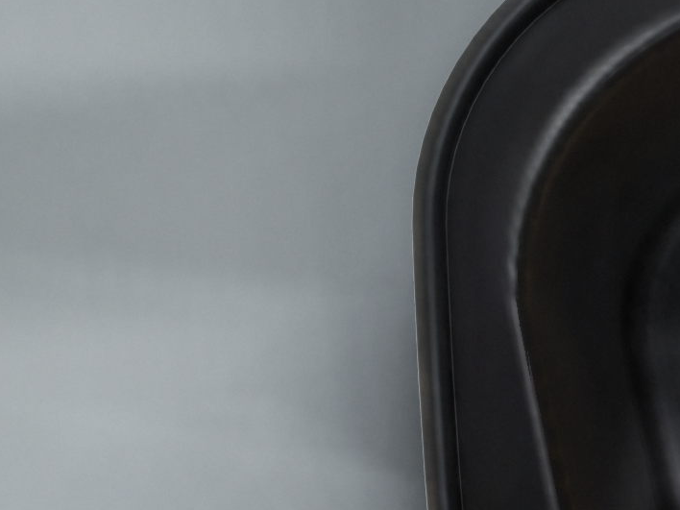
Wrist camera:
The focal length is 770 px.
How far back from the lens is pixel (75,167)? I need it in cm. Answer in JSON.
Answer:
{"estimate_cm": 19.7}
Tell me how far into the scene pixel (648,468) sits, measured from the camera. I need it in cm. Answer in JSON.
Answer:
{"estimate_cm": 13.8}
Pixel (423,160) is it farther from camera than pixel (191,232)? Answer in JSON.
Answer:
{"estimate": false}
